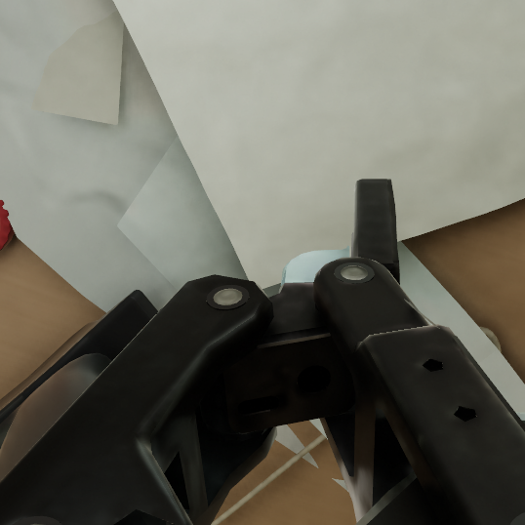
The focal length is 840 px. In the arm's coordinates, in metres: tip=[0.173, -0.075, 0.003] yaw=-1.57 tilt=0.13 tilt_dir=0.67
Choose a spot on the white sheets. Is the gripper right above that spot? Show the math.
White sheets: pixel (68, 72)
Where the gripper would land: (474, 125)
Gap right in the image ≈ -0.126 m
Gap up in the image ≈ 0.012 m
Image right, in the arm's axes = (cos(yaw), sin(yaw)) = (cos(-1.57), sin(-1.57)) = (0.001, -1.000)
Image up, in the arm's axes = (-sin(yaw), cos(yaw)) = (1.000, 0.001)
Move = gap right × image right + gap up × image up = -0.126 × (0.001, -1.000) + 0.012 × (1.000, 0.001) = (0.012, 0.126) m
Goal = tip + move = (0.173, -0.075) + (0.012, 0.126) = (0.185, 0.051) m
Length of the move = √(0.012² + 0.126²) = 0.127 m
Lined up (within 0.02 m)? 0.127 ≥ 0.02, so no
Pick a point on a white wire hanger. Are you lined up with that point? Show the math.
White wire hanger: pixel (258, 490)
Where the gripper would land: (474, 125)
Gap right in the image ≈ -0.071 m
Gap up in the image ≈ -0.143 m
Image right, in the arm's axes = (cos(yaw), sin(yaw)) = (cos(-1.57), sin(-1.57)) = (0.001, -1.000)
Image up, in the arm's axes = (-sin(yaw), cos(yaw)) = (1.000, 0.001)
Move = gap right × image right + gap up × image up = -0.071 × (0.001, -1.000) + (-0.143) × (1.000, 0.001) = (-0.143, 0.071) m
Goal = tip + move = (0.173, -0.075) + (-0.143, 0.071) = (0.030, -0.004) m
Length of the move = √((-0.143)² + 0.071²) = 0.160 m
Lined up (within 0.02 m)? 0.160 ≥ 0.02, so no
